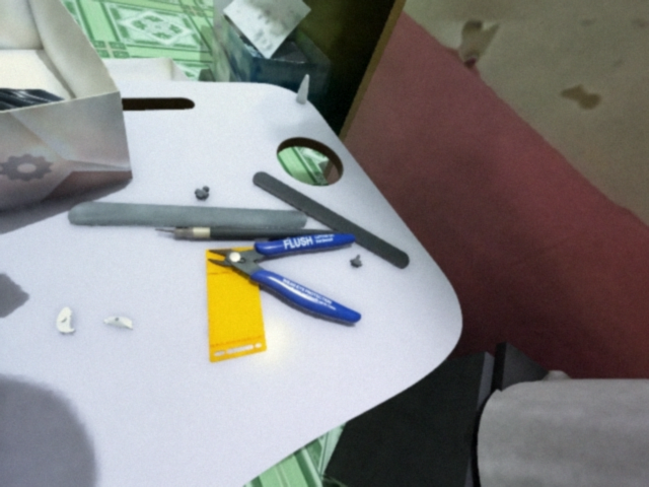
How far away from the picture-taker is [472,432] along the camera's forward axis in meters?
0.20

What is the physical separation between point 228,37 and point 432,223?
632mm

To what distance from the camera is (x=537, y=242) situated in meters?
0.34

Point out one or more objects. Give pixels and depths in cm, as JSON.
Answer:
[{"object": "hobby knife", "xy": [232, 231], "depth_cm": 21.2}, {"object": "blue side cutters", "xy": [343, 314], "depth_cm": 20.2}, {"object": "light grey sanding stick", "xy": [122, 210], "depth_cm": 19.9}, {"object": "small white crescent", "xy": [67, 320], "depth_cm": 15.4}, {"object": "dark grey sanding stick", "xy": [315, 211], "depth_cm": 26.0}, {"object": "flat yellow plate", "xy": [235, 308], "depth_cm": 18.8}]

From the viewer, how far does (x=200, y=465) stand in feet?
0.46

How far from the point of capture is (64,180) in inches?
7.18

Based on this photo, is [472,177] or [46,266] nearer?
[46,266]

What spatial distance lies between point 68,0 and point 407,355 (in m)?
1.25

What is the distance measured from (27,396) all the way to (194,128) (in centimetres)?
24.4

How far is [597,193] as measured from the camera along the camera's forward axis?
0.28 metres

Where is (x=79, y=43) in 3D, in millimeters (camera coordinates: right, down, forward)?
(-180, -147, 191)

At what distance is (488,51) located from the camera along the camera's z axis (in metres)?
0.33

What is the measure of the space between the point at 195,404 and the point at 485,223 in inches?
16.30

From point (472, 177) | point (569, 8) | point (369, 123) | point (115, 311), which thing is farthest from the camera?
point (369, 123)

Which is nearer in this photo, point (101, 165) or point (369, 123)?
point (101, 165)

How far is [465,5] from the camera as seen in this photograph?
332 mm

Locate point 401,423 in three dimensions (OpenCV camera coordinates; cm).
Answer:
(8.4, 19.7, 28.4)

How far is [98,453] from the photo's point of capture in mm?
132
